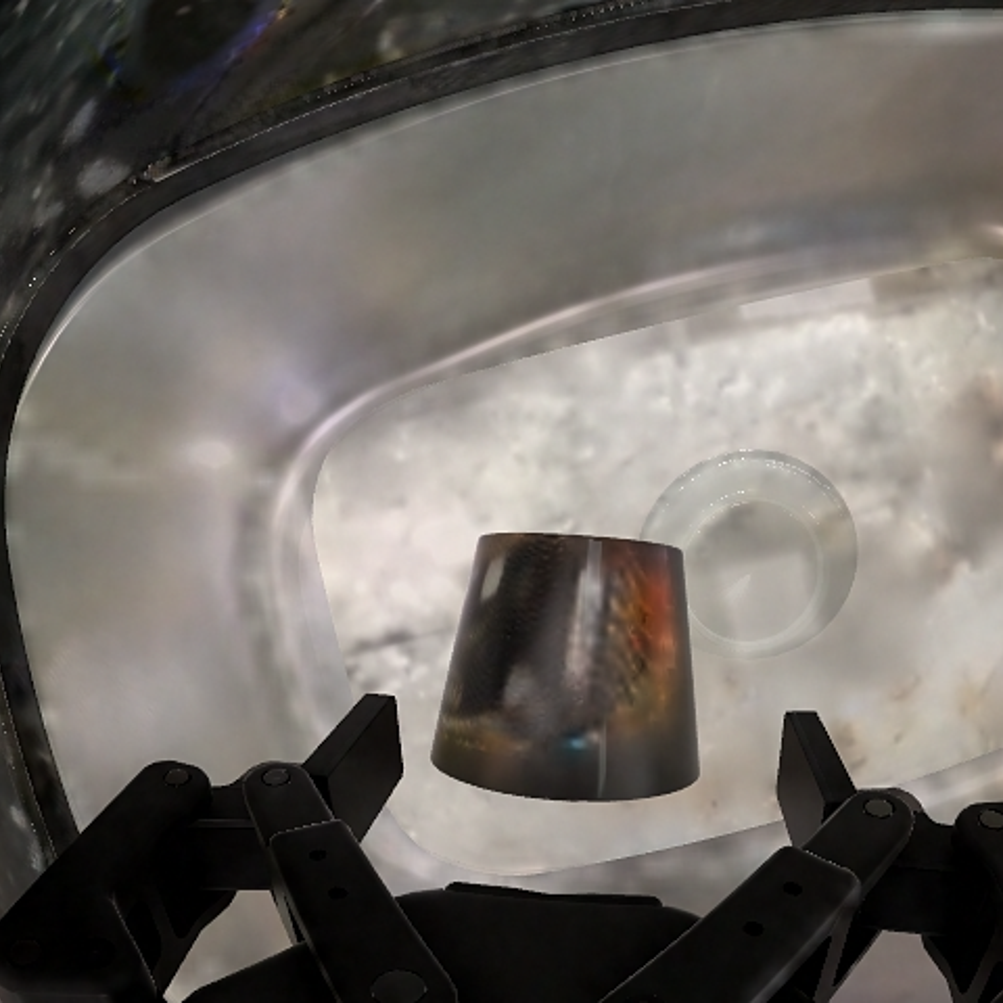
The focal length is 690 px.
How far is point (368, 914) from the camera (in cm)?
6.8
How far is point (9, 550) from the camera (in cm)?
16.5
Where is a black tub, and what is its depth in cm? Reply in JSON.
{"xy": [540, 698], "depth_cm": 19.8}
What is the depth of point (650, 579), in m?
0.218
